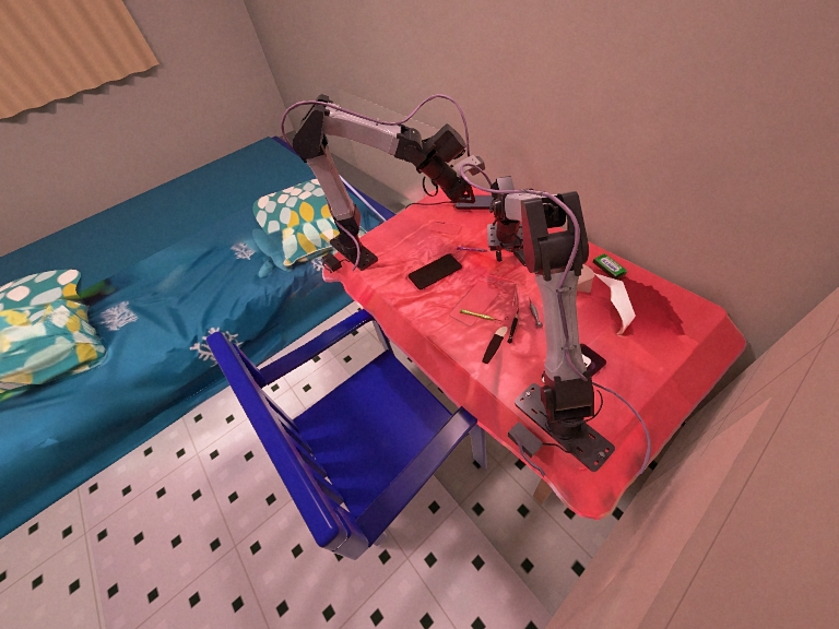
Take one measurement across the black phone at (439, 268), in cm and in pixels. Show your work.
Actual span ≈ 16.0 cm
Opposite edges: (413, 283), (456, 259)
Apparent span = sqrt((456 - 413)^2 + (283 - 259)^2) = 49 px
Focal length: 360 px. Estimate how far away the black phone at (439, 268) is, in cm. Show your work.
Depth = focal length * actual span / apparent span = 360 * 16.0 / 49 = 117.6 cm
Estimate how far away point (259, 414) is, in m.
0.724
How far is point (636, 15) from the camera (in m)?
0.741
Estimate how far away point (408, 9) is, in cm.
118.5
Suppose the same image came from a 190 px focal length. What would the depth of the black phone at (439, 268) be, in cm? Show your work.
Depth = focal length * actual span / apparent span = 190 * 16.0 / 49 = 62.0 cm
